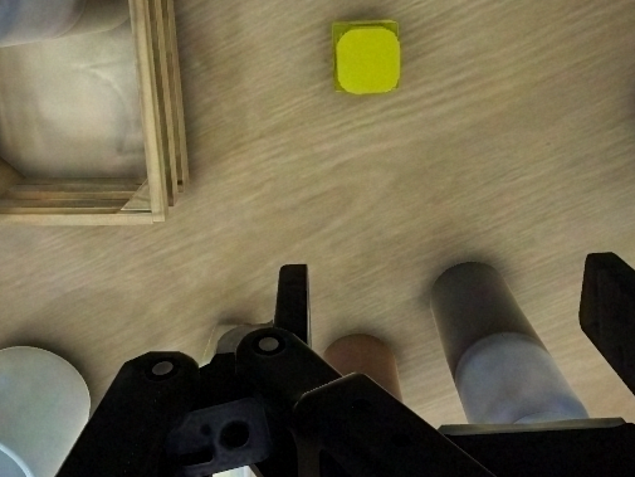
What distance separates pixel (6, 116) from the camera, in m? Round it. Reply in plain English. Pixel (6, 116) is at a depth of 0.35 meters.
Estimate how far pixel (496, 259) lies from the small yellow toy block seen at (364, 72) in the physical scene. Report lengths in m. Round it. Reply in plain English. The 3D distance between the small yellow toy block seen at (364, 72) and pixel (496, 259) comes to 0.16 meters.
Need to know the nearer one: the sauce bottle seen at (518, 375) or pixel (167, 321). Reply in plain English. Out of the sauce bottle seen at (518, 375) and pixel (167, 321), closest to the camera is the sauce bottle seen at (518, 375).
What is the direct line distance between the sauce bottle seen at (518, 375) and pixel (4, 42), in m? Round it. Reply in plain English. The distance separating the sauce bottle seen at (518, 375) and pixel (4, 42) is roughly 0.23 meters.
depth from camera for the small yellow toy block seen at (364, 72)
Report lengths in m. Round it. Reply in plain English. From where the picture was taken, the small yellow toy block seen at (364, 72) is about 0.28 meters away.
Work out how far pixel (503, 346) is from the camera's viewpoint. Report lengths in m. Round it. Reply in plain English. Looking through the camera, pixel (503, 346) is about 0.28 meters away.
how far away is pixel (496, 259) from the camera in this shot
Report lengths in m. Round it. Reply in plain English. The depth of pixel (496, 259) is 0.38 meters.
